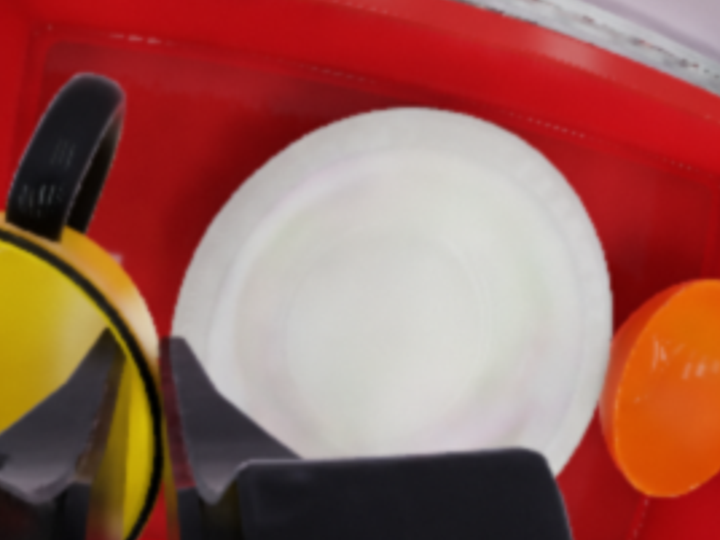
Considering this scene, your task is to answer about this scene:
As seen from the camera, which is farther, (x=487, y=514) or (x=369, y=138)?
(x=369, y=138)

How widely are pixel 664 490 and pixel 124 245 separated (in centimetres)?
30.7

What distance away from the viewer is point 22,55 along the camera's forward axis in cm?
25.9

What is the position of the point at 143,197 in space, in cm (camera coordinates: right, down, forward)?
(-9.7, -3.3, 29.1)

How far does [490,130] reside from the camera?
0.938 feet

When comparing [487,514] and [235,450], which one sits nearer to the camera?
[487,514]

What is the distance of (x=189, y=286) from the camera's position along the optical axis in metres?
0.259

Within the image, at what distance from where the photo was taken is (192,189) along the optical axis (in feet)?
0.973

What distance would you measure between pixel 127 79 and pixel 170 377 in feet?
0.688

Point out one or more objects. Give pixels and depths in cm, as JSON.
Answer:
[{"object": "orange bowl", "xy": [702, 404], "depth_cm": 36.5}]

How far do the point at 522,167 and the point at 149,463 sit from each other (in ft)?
0.723

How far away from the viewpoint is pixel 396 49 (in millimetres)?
273

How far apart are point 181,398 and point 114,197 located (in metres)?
0.208

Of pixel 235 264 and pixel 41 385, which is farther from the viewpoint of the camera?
pixel 235 264

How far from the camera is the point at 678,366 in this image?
37.6 centimetres

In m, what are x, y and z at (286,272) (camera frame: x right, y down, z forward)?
(-0.034, 0.001, 0.308)

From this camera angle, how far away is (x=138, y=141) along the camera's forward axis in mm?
287

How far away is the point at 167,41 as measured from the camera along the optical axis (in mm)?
284
